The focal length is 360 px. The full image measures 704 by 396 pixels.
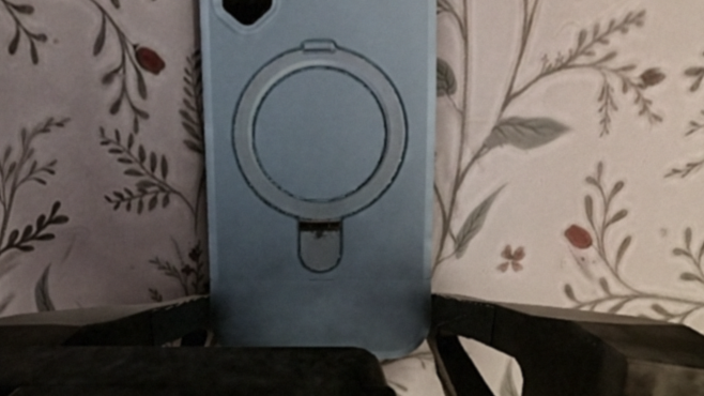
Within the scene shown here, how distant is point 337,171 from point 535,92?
0.255ft

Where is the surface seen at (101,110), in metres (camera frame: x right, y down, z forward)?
(-0.091, -0.031, 0.120)

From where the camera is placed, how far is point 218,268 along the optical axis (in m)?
0.117

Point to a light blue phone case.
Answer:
(278, 155)

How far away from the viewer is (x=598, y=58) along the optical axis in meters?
0.138

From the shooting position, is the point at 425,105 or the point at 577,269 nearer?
the point at 425,105

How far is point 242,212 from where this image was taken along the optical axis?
0.116 metres

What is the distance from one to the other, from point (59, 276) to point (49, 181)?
1.43 inches

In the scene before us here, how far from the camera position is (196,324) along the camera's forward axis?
0.105 metres

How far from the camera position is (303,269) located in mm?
120

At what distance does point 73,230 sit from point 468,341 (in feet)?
0.510

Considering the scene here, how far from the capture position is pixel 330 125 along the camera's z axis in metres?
0.115

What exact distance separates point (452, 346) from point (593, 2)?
0.127m

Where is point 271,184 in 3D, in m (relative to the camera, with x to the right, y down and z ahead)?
(-0.028, -0.004, 0.116)

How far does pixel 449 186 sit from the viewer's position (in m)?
0.138

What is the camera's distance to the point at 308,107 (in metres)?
0.114

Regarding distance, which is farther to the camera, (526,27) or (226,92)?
(526,27)
